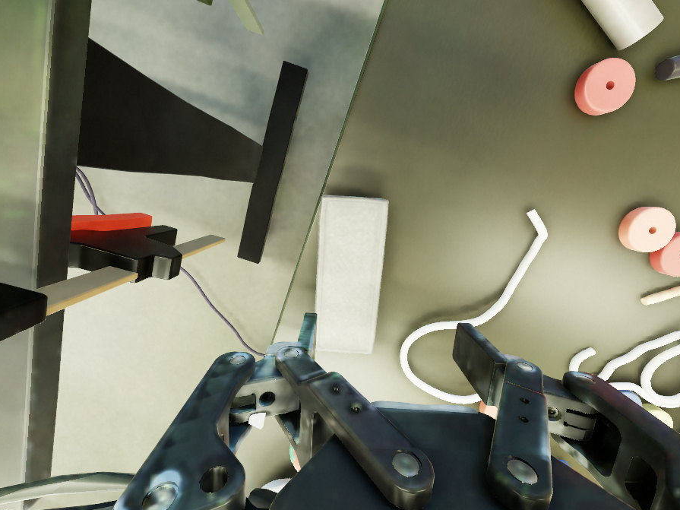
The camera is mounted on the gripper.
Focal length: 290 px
The orange disc at pixel <644, 226> — depth, in m? Number only.
0.236
Give me the direct distance from the grey block at pixel <344, 242> to the orange disc at pixel <644, 226>. (Unit: m) Number only.
0.242
depth of the grey block at pixel <344, 242>
(Unit: m) Number only.
0.220
From where this photo was taken, how far away is pixel <368, 175>, in m? Number only.
0.237
When you look at this photo, can you tell me which of the two, pixel <358, 46> or pixel <525, 204>, is positioned farther away from the camera that took it?
pixel <358, 46>
